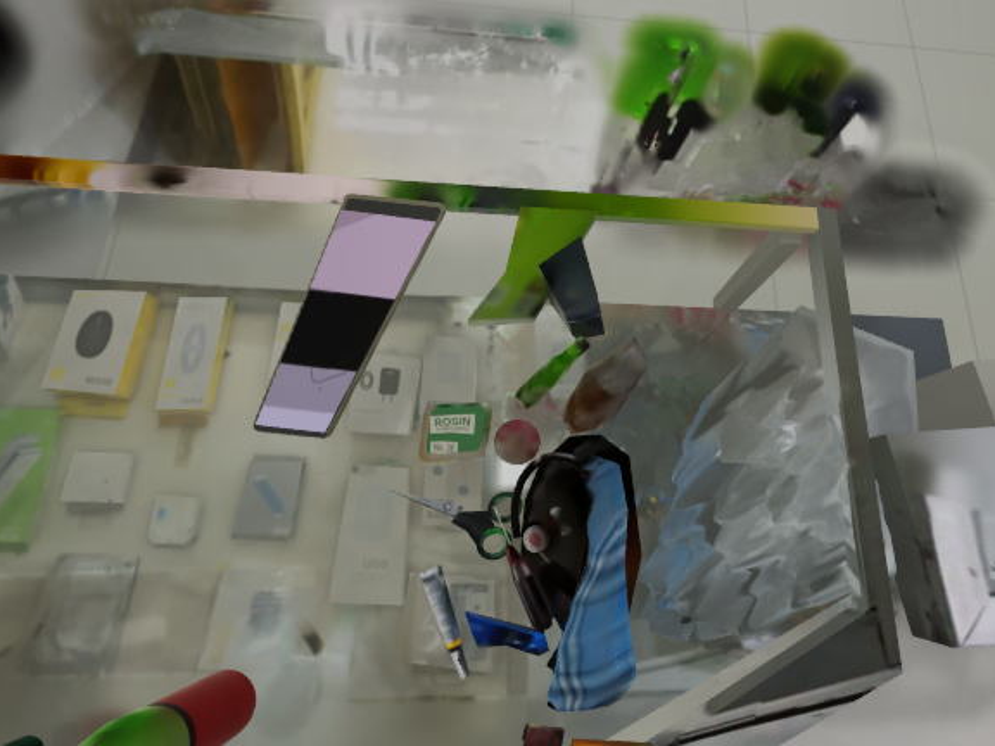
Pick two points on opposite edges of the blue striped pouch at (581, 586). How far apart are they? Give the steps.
Physical size ≈ 23.6 cm
Edges: (564, 442), (597, 707)
Size in the image = √((597 − 564)² + (707 − 442)²) = 267 px
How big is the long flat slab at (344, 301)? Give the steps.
Physical size ≈ 28.4 cm
Edges: (277, 433), (398, 198)
Size in the image = √((398 − 277)² + (433 − 198)²) = 264 px
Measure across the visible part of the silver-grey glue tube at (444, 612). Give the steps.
Physical size ≈ 8.7 cm
Edges: (430, 569), (462, 666)
Size in the image = √((462 − 430)² + (666 − 569)²) = 102 px
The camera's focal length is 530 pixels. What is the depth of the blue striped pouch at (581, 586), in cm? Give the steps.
Distance = focal length × physical size / size in the image = 530 × 23.6 / 267 = 46.8 cm
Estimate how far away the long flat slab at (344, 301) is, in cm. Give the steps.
Distance = focal length × physical size / size in the image = 530 × 28.4 / 264 = 57.0 cm
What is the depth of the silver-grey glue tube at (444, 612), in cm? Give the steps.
Distance = focal length × physical size / size in the image = 530 × 8.7 / 102 = 45.2 cm
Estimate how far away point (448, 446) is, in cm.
51.4
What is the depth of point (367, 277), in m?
0.571
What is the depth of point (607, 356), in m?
0.578
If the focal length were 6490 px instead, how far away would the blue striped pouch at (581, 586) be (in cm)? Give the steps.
Distance = focal length × physical size / size in the image = 6490 × 23.6 / 267 = 573.6 cm
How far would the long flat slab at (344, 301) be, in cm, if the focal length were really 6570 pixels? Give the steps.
Distance = focal length × physical size / size in the image = 6570 × 28.4 / 264 = 706.8 cm
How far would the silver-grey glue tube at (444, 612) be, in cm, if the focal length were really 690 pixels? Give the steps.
Distance = focal length × physical size / size in the image = 690 × 8.7 / 102 = 58.9 cm
